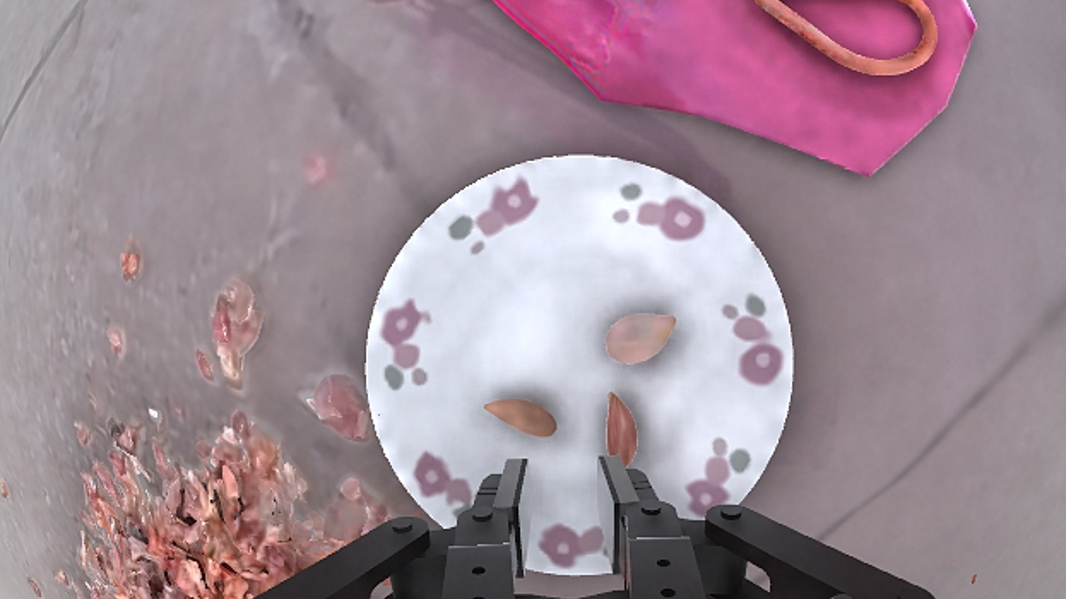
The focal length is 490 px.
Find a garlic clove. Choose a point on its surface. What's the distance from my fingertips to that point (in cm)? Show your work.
Where the fingertips would meet: at (564, 493), depth ~ 14.9 cm
Garlic clove: at (644, 344), depth ~ 16.7 cm
Forward = object depth - fingertip depth = 16.7 - 14.9 = 1.8 cm
Right of the fingertips ~ 2.8 cm
Down from the fingertips ~ -4.7 cm
Distance = sqrt(forward**2 + right**2 + down**2) = sqrt(1.8**2 + 2.8**2 + (-4.7)**2) = 5.8 cm
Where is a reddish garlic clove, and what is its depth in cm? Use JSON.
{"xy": [625, 444], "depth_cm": 17.7}
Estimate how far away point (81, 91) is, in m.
0.16
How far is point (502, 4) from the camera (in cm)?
15.8
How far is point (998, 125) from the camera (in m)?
0.16
